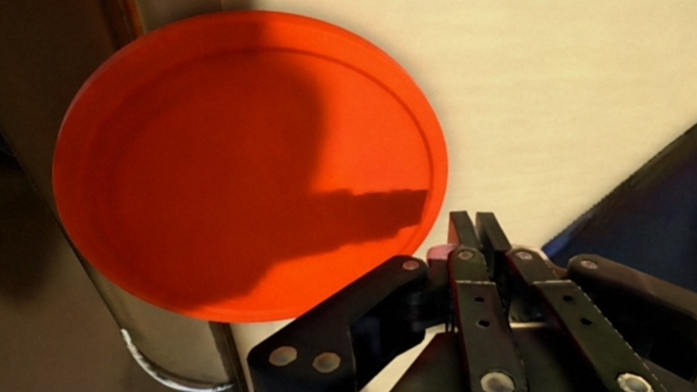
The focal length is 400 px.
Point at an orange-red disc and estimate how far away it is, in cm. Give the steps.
Location: (242, 180)
Opposite edges: (79, 251), (409, 75)
Size in the image = √((409 − 79)² + (251 − 75)²) = 374 px
Real size ≈ 14.6 cm
Depth = focal length × real size / size in the image = 400 × 14.6 / 374 = 15.6 cm
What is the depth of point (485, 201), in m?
0.230
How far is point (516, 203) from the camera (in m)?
0.241
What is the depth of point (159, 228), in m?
0.164
